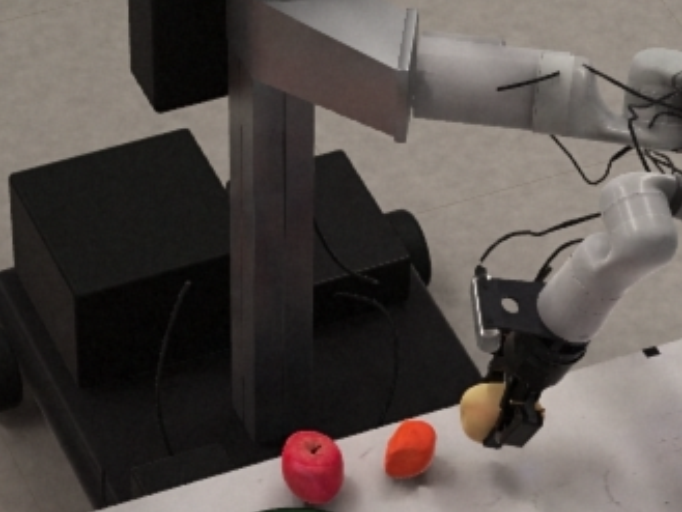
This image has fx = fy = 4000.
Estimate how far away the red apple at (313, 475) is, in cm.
444.4
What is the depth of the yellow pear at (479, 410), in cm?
433.9
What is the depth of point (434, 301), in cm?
526.6
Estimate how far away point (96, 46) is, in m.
5.759
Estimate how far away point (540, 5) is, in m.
5.884
